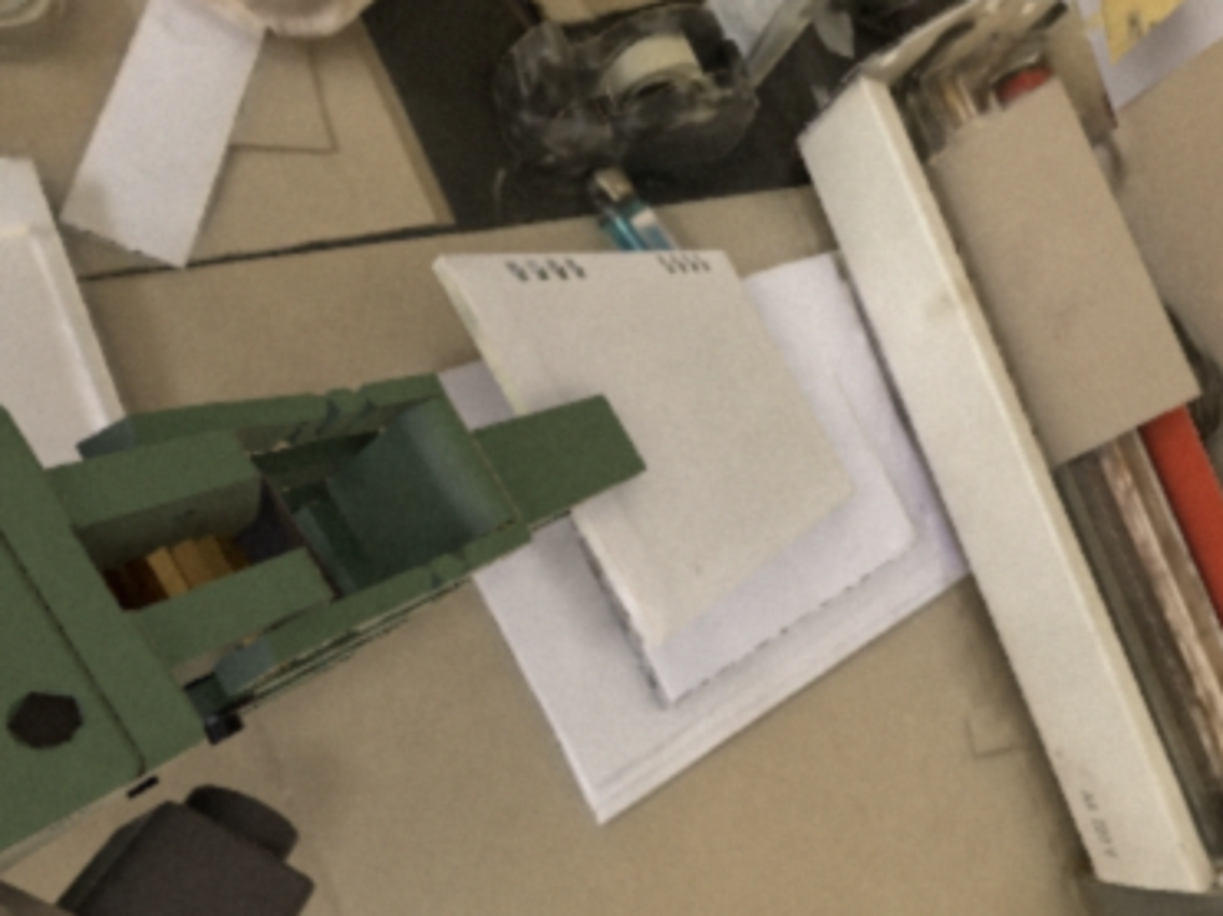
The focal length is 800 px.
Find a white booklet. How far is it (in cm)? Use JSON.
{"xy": [664, 321], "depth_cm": 26.4}
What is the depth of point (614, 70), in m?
0.31
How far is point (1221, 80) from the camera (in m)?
0.35
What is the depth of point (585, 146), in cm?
29.9
